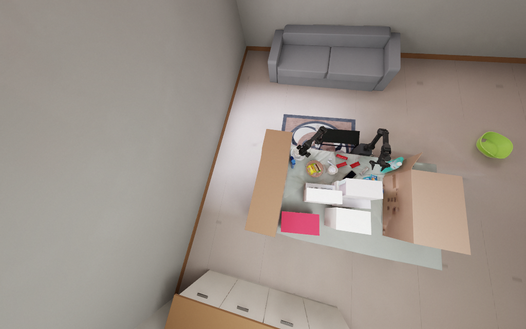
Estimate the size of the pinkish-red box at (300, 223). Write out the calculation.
Actual size ~ 37.5 cm
Endpoints: (281, 221), (319, 225)
Apparent size = sqrt((319 - 281)**2 + (225 - 221)**2) = 38 px
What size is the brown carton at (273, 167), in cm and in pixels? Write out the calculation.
Actual size ~ 109.2 cm
Endpoints: (260, 233), (281, 130)
Apparent size = sqrt((281 - 260)**2 + (233 - 130)**2) = 105 px
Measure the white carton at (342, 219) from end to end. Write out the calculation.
Actual size ~ 49.6 cm
Endpoints: (324, 217), (370, 223)
Apparent size = sqrt((370 - 324)**2 + (223 - 217)**2) = 46 px
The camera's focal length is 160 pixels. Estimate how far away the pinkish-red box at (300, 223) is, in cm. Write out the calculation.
Distance from the camera = focal length * actual size / apparent size = 160 * 37.5 / 38 = 157.9 cm
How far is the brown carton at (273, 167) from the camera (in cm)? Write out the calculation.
Distance from the camera = focal length * actual size / apparent size = 160 * 109.2 / 105 = 166.4 cm
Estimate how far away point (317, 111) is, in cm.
291.2
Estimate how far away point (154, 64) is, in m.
1.43
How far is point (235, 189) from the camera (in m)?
2.71
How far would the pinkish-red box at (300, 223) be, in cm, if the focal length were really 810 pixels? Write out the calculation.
Distance from the camera = focal length * actual size / apparent size = 810 * 37.5 / 38 = 799.3 cm
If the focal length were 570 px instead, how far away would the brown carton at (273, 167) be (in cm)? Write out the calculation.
Distance from the camera = focal length * actual size / apparent size = 570 * 109.2 / 105 = 592.8 cm
